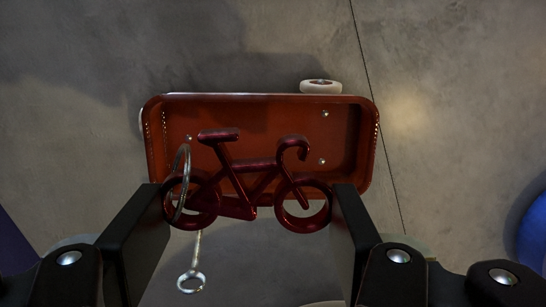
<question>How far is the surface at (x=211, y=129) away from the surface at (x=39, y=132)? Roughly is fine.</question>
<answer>Around 0.14 m.</answer>
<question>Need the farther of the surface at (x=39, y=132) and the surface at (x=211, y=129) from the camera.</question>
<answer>The surface at (x=39, y=132) is the farther one.</answer>
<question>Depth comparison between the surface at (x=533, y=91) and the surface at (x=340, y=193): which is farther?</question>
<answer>The surface at (x=533, y=91).</answer>
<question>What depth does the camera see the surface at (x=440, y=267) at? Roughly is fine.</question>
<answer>0.08 m or so.</answer>
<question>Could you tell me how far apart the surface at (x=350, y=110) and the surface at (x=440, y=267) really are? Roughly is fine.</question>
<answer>Around 0.10 m.</answer>
